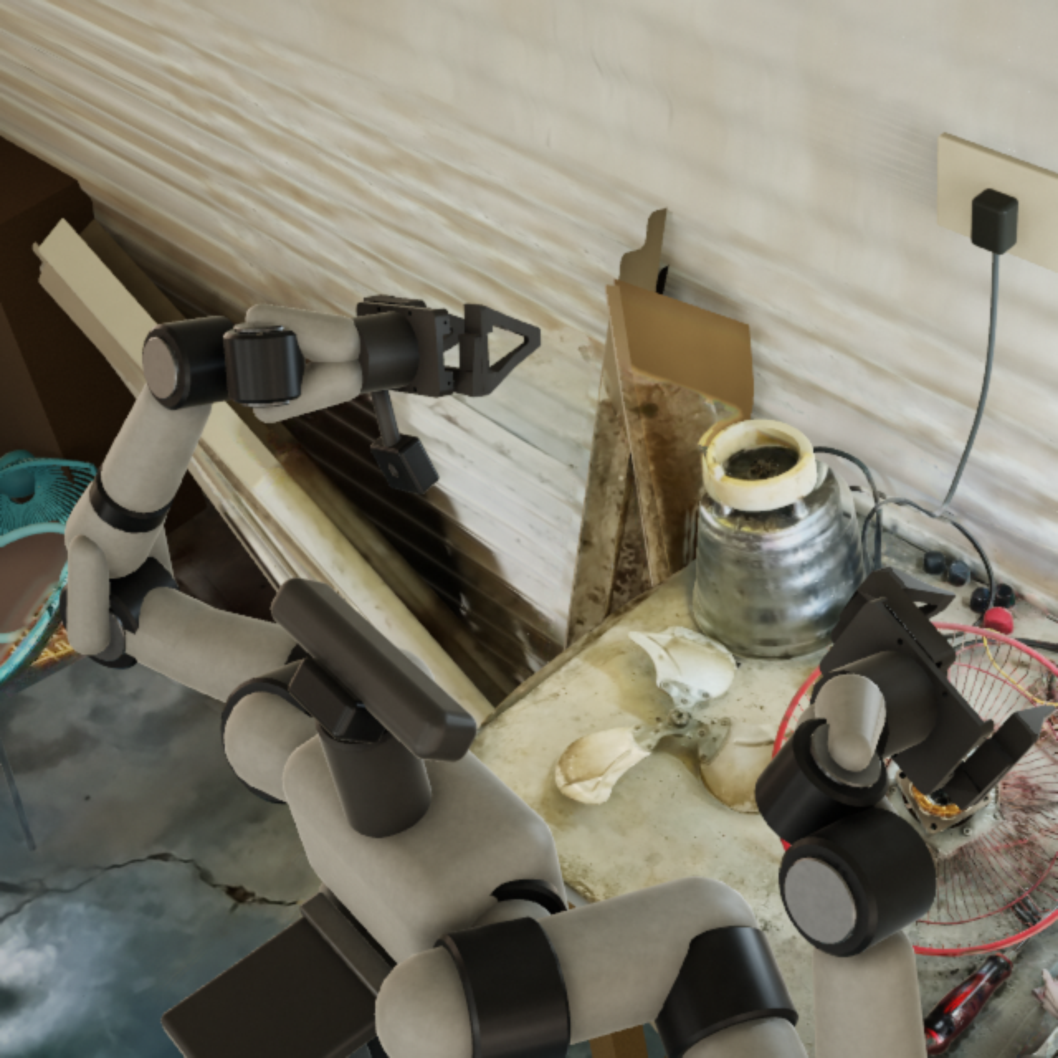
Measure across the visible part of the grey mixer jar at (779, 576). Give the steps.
Real size ≈ 23.0 cm
Edges: (774, 662), (790, 426)
Size in pixels = sqrt((790 - 774)^2 + (662 - 426)^2) = 237 px
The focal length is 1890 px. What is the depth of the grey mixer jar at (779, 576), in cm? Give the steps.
Depth = focal length * real size / size in pixels = 1890 * 23.0 / 237 = 183.4 cm
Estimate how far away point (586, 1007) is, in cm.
117.0
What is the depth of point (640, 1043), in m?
2.140
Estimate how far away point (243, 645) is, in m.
1.510
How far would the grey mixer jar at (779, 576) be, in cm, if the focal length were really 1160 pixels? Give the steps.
Depth = focal length * real size / size in pixels = 1160 * 23.0 / 237 = 112.6 cm
